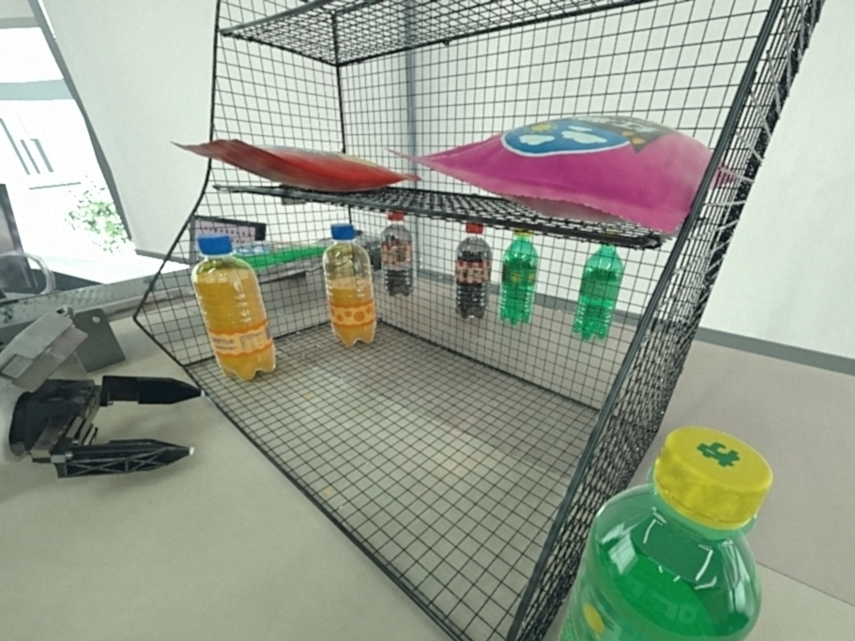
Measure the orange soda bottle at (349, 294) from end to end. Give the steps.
Actual span ≈ 13.6 cm
Opposite edges: (343, 240), (355, 341)
Span in the image = √((355 − 343)² + (341 − 240)²) = 102 px
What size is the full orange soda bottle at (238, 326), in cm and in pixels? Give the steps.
Actual span ≈ 13.6 cm
Opposite edges: (216, 255), (253, 375)
Span in the image = √((253 − 216)² + (375 − 255)²) = 126 px
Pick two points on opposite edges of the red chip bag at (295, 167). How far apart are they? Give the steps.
Actual span ≈ 4.0 cm
Opposite edges: (293, 185), (298, 147)
Span in the image = √((298 − 293)² + (185 − 147)²) = 38 px
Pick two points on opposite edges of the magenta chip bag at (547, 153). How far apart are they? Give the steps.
Actual span ≈ 5.2 cm
Opposite edges: (539, 212), (552, 119)
Span in the image = √((552 − 539)² + (212 − 119)²) = 94 px
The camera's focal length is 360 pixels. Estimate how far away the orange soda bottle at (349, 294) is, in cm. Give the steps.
Depth = focal length × actual span ÷ span in the image = 360 × 13.6 ÷ 102 = 48.0 cm
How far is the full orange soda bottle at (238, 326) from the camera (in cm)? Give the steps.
Depth = focal length × actual span ÷ span in the image = 360 × 13.6 ÷ 126 = 38.9 cm
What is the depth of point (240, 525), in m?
0.267
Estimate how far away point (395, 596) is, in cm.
22.7
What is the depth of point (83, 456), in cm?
27.1
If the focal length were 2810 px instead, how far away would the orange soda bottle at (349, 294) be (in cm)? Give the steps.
Depth = focal length × actual span ÷ span in the image = 2810 × 13.6 ÷ 102 = 374.7 cm
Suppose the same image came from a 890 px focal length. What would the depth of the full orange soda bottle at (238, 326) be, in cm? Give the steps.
Depth = focal length × actual span ÷ span in the image = 890 × 13.6 ÷ 126 = 96.1 cm
